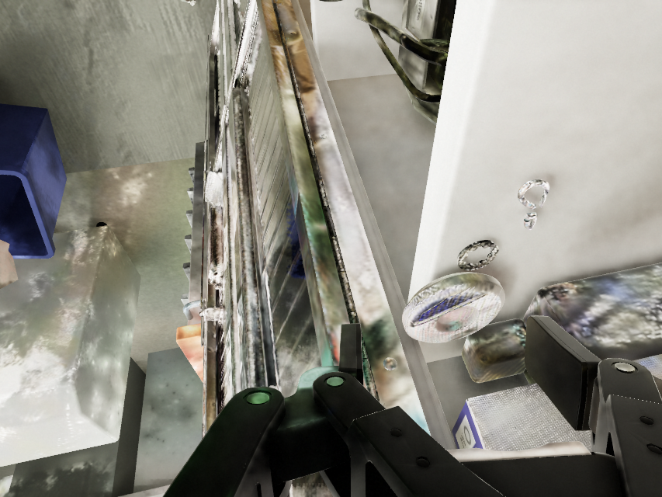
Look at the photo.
Distance, the round disc at pixel (458, 316) to the lock washer at pixel (462, 261)? -> approx. 3.1 cm
Looking at this photo, is the spot at (276, 91) farther from the camera than the round disc at pixel (458, 316)? True or false? -> true
I'd like the distance from the camera to the lock washer at pixel (462, 261). -> approx. 16.3 cm
At what distance from the camera does the spot at (632, 463) appear? -> approx. 7.0 cm
Report the depth value at the spot at (315, 321). -> approx. 21.4 cm
Compute the depth of the spot at (292, 128) in camera coordinates. -> approx. 31.3 cm
depth from camera for the spot at (285, 367) -> approx. 30.2 cm
